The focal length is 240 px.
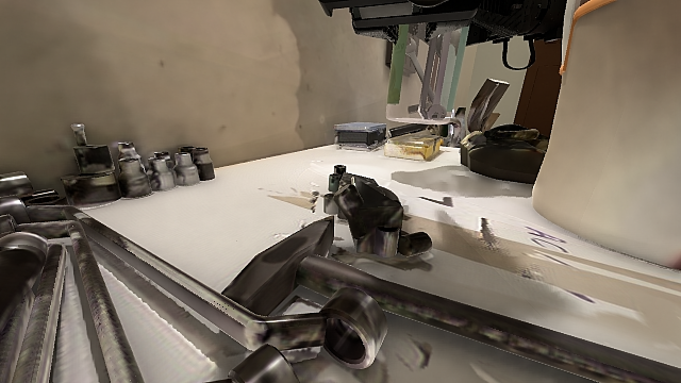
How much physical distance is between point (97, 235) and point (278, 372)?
0.499 ft

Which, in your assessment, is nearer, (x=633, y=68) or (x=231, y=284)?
(x=231, y=284)

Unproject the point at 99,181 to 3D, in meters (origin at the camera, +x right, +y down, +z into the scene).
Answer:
(-0.217, -0.009, 0.221)

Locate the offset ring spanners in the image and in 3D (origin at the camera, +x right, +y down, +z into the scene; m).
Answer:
(355, 318), at (0.005, 0.043, 0.083)

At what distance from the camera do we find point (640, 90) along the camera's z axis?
15.4 cm

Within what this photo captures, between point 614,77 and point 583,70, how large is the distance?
0.025m

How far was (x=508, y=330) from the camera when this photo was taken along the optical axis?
0.094 metres

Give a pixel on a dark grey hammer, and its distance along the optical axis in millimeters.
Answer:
[609,366], 83 millimeters

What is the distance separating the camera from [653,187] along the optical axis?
155mm

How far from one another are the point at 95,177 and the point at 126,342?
0.700ft

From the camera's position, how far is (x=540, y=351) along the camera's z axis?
0.089 metres

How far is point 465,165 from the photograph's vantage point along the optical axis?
422 millimetres

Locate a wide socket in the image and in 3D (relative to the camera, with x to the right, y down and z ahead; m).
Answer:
(95,182), at (-0.219, -0.008, 0.218)

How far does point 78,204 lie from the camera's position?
21.7cm

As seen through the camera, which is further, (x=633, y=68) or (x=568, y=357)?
(x=633, y=68)

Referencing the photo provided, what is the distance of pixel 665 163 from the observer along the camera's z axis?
15.0cm

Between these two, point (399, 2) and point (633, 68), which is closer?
point (399, 2)

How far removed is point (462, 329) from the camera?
9.9cm

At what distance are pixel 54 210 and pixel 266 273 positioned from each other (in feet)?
0.601

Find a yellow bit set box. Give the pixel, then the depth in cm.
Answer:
[418, 145], 45.1 cm

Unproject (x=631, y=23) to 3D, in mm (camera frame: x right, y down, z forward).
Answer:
(180, -104, 152)
